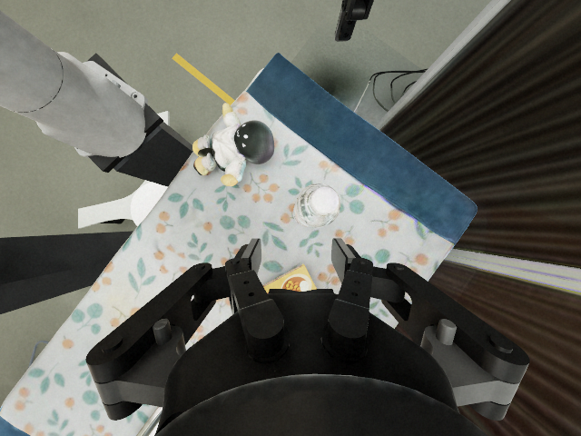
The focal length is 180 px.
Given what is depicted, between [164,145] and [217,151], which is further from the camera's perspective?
[164,145]

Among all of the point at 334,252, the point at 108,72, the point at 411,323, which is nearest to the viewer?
the point at 411,323

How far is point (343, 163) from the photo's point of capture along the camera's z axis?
420 millimetres

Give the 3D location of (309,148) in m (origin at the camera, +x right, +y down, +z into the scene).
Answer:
(0.043, -0.159, 0.419)

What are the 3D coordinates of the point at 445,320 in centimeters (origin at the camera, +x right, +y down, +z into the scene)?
(5.8, 3.8, 6.9)

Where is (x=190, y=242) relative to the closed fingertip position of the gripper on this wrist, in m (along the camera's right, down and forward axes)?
(-0.228, 0.027, 0.253)

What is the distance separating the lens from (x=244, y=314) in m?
0.062

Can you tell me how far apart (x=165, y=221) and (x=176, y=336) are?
0.411m

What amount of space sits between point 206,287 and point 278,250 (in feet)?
1.015

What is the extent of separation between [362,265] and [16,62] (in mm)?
451

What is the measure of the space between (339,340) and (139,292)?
50.8 cm

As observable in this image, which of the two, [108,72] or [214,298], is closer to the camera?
[214,298]

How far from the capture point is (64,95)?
10.82 inches

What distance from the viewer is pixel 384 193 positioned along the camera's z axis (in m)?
0.420

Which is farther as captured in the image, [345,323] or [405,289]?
[405,289]

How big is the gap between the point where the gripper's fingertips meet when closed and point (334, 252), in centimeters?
3.1

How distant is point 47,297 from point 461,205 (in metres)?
1.173

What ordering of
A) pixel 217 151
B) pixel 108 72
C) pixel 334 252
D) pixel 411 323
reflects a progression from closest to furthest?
pixel 411 323 → pixel 334 252 → pixel 217 151 → pixel 108 72

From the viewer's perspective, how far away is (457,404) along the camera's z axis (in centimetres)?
5.7

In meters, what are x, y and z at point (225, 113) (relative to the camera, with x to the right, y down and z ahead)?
(-0.129, -0.208, 0.364)

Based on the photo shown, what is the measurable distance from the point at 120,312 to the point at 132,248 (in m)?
0.141

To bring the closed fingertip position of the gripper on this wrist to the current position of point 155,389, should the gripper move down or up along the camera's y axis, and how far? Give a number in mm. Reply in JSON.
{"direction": "down", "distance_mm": 25}

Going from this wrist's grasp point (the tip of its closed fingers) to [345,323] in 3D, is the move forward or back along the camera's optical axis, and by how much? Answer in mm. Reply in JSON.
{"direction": "back", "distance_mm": 97}

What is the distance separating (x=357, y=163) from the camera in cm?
42.1

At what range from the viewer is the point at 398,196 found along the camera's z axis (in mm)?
420

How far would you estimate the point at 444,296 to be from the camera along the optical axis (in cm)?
8.1

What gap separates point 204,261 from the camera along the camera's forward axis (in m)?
0.407
